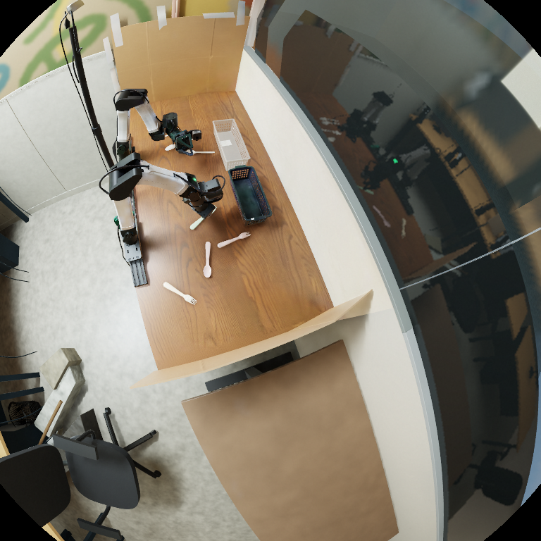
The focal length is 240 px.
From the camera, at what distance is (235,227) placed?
1.052 meters

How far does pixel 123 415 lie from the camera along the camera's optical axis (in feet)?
4.097

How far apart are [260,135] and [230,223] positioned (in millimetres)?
620

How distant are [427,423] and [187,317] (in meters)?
1.004

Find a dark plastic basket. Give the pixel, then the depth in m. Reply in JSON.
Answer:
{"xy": [248, 201], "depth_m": 1.103}

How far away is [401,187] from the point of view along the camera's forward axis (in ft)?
1.888

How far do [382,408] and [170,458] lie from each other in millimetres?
1487

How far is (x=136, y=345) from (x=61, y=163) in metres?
1.560

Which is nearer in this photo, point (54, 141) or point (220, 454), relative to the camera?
point (220, 454)

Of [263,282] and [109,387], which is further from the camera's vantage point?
[109,387]

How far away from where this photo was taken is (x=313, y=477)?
79.0 centimetres

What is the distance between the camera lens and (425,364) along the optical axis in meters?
0.628

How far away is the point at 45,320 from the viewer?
126.2 centimetres

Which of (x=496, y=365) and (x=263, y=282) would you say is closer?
(x=496, y=365)

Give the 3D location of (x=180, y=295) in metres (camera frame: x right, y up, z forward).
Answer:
(-0.362, -0.101, 0.906)

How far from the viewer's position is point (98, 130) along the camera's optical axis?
55.3 cm

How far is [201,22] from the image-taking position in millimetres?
760

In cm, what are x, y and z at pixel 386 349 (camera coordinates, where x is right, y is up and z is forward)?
(42.6, -29.1, 76.8)
